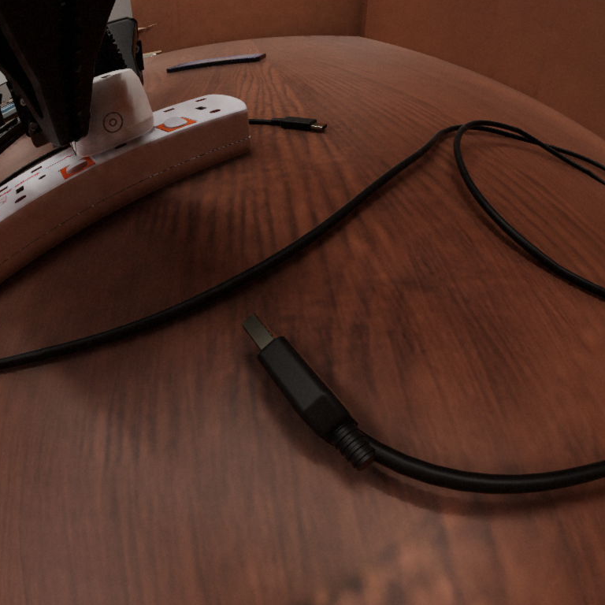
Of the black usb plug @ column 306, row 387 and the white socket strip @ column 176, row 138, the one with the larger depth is the white socket strip.
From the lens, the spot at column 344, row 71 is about 38.5 cm away.
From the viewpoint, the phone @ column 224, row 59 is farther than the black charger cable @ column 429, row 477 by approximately 41.5 cm.
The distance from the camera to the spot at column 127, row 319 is 10.3 cm.
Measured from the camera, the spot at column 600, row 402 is 7.5 cm away.
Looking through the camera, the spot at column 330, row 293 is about 10.7 cm away.
